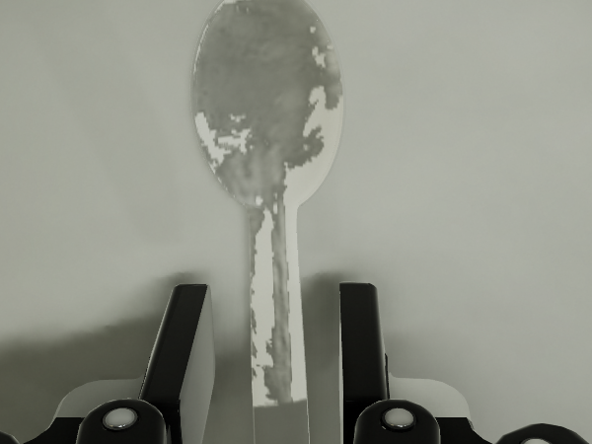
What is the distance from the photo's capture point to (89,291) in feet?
0.58

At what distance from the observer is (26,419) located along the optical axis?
0.628 ft

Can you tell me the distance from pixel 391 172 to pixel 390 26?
0.03 metres

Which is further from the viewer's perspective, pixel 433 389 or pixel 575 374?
pixel 575 374

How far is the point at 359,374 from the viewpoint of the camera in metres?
0.13

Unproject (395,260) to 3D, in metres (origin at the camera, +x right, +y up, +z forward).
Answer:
(0.020, -0.008, 0.171)

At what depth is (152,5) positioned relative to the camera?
0.15m

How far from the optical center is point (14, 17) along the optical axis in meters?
0.15

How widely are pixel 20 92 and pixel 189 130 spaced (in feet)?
0.10

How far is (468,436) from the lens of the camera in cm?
12.2

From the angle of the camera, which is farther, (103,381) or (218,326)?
(218,326)

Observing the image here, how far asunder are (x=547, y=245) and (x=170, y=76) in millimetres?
80

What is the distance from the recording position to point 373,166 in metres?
0.16

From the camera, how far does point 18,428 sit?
0.632 ft

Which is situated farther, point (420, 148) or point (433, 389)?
point (420, 148)

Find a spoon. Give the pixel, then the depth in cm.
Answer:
(245, 105), 15.6 cm

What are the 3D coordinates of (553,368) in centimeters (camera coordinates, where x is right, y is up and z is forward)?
(5.5, -3.1, 18.2)

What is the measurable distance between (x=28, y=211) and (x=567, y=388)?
119 mm
